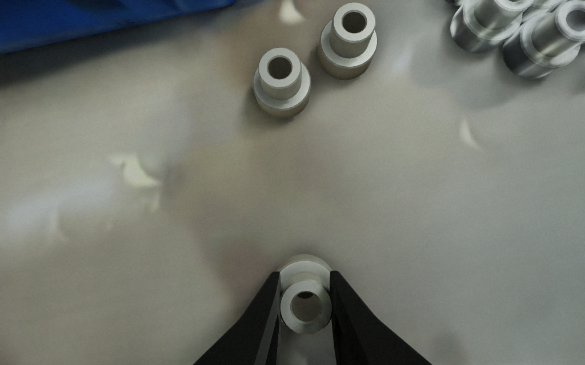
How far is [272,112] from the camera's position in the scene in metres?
0.139

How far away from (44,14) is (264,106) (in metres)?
0.118

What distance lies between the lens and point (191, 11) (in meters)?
0.152

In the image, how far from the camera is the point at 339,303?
0.081 meters

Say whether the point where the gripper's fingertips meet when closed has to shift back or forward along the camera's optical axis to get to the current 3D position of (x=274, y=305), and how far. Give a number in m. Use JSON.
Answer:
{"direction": "back", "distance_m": 0.024}

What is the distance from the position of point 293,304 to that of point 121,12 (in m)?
0.168

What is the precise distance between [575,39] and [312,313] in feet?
0.536

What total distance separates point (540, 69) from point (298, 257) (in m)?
0.151

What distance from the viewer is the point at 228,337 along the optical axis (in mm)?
63

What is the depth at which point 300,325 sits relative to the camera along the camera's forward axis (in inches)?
3.85

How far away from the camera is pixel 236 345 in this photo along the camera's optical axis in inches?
2.37

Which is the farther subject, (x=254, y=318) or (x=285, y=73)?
(x=285, y=73)

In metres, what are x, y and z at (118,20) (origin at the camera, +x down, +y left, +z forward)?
(-0.088, 0.094, 0.148)

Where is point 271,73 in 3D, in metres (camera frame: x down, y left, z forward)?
(-0.053, 0.010, 0.131)

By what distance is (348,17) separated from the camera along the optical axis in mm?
127

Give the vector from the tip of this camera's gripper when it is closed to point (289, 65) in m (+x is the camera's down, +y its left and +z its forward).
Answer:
(-0.094, 0.006, 0.020)

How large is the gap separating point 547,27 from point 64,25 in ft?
0.782

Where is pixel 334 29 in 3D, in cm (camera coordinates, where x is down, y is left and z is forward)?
(-6.9, -1.9, 12.3)

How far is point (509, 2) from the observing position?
12.2 cm

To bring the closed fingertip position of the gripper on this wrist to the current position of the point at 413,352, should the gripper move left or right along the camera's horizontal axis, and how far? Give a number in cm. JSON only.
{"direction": "right", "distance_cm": 2.0}

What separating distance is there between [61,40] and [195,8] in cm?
7.8

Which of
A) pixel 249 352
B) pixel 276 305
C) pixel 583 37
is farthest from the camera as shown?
pixel 583 37

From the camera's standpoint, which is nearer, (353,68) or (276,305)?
(276,305)

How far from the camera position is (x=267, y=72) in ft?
0.399

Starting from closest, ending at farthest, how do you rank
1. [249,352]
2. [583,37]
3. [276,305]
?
[249,352] < [276,305] < [583,37]

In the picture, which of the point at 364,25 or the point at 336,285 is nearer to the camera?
the point at 336,285

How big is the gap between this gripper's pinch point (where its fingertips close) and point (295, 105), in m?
0.082
